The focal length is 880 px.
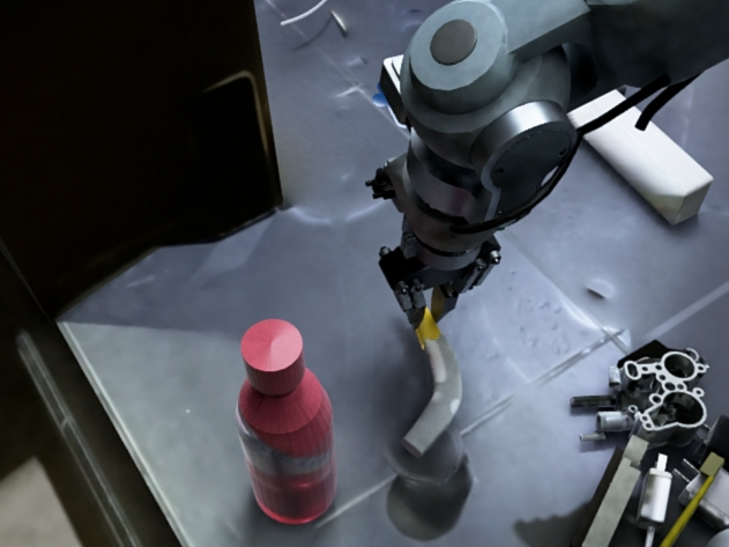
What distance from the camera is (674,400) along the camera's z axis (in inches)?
28.70

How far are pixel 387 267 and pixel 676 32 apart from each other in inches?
10.90

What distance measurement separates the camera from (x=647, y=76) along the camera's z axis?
1.597 feet

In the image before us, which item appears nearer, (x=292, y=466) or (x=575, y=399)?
(x=292, y=466)

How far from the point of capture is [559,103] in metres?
0.481

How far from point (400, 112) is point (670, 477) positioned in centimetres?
35.8

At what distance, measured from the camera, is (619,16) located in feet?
1.438

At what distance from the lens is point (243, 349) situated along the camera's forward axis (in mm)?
537

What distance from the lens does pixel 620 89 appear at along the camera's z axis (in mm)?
955

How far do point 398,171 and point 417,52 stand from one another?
0.130 metres

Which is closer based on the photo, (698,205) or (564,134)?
(564,134)

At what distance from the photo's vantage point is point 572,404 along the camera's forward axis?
743mm

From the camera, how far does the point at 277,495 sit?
0.643 m

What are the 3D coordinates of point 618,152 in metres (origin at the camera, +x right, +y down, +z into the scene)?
(0.257, -0.123, 0.900)

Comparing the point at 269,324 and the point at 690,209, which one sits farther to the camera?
the point at 690,209

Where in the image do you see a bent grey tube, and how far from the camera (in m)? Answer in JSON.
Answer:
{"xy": [439, 420], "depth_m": 0.706}

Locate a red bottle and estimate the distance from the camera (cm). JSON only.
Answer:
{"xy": [290, 466], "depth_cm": 60.2}

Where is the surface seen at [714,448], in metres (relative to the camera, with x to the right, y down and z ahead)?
(0.277, 0.138, 0.698)

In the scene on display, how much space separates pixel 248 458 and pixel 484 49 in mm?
326
